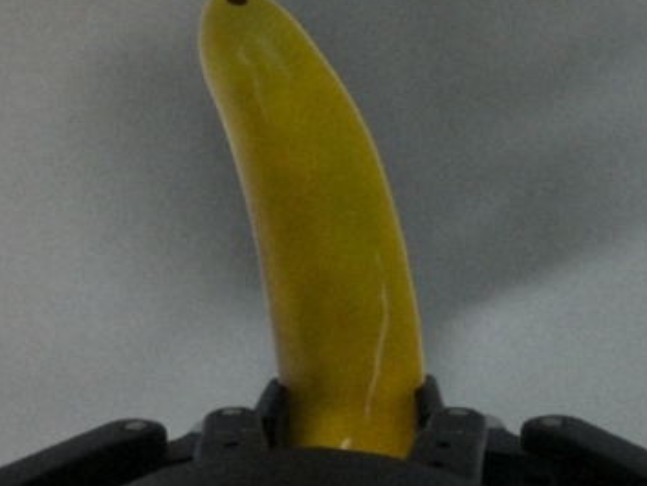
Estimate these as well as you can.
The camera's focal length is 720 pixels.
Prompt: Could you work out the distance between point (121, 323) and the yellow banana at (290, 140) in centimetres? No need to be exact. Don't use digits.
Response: eleven centimetres

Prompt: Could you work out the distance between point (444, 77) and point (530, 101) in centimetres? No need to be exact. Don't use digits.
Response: three centimetres

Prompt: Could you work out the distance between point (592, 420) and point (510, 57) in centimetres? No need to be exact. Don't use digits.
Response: twelve centimetres

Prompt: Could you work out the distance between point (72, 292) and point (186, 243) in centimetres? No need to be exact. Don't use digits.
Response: four centimetres

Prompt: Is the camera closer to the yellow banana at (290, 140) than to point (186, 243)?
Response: yep

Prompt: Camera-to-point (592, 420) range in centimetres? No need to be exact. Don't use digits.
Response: twenty-three centimetres

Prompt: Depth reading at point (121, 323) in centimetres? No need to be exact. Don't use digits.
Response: twenty-four centimetres

